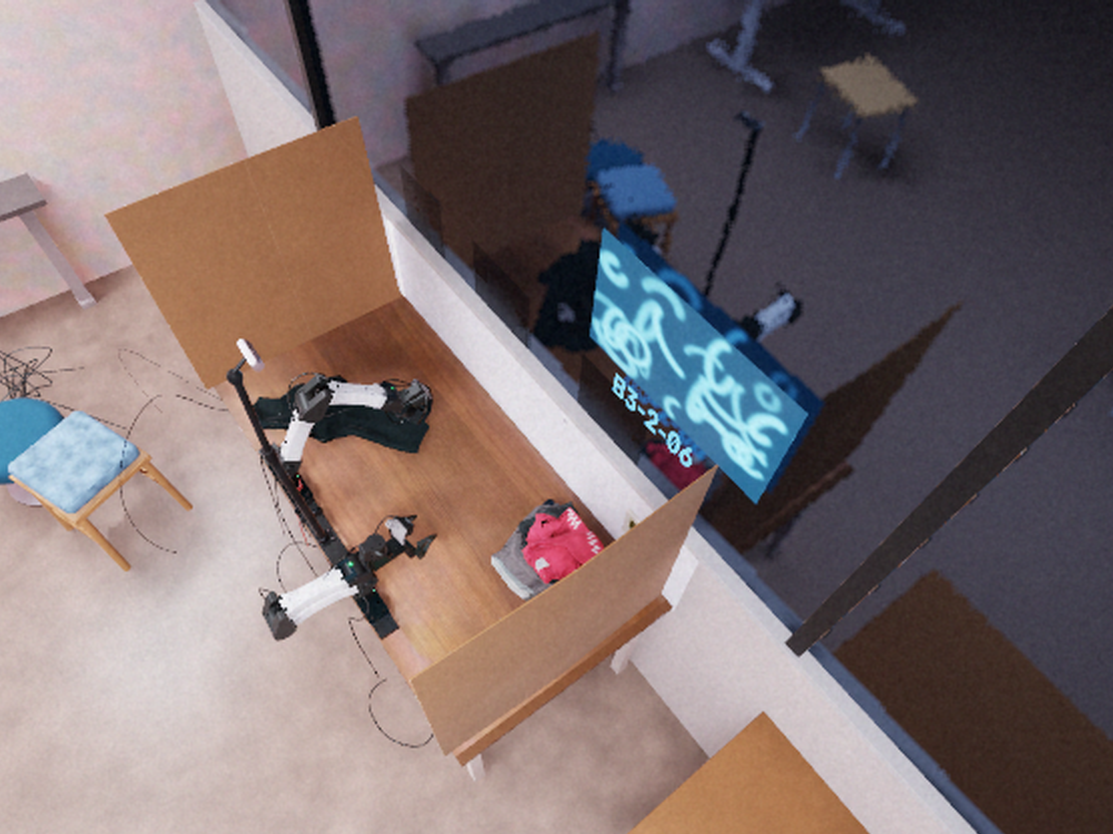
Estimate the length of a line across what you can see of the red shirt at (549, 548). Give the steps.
Physical size ≈ 21.9 cm
Opposite edges: (529, 565), (583, 521)
Size in the image = sqrt((583 - 529)^2 + (565 - 521)^2) = 70 px
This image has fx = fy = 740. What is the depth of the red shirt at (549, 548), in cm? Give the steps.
Distance = focal length * physical size / size in the image = 740 * 21.9 / 70 = 231.5 cm
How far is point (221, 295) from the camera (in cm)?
243.4
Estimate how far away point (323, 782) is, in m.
2.710
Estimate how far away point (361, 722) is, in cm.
282.6
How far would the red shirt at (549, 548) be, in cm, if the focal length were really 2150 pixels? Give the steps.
Distance = focal length * physical size / size in the image = 2150 * 21.9 / 70 = 672.6 cm
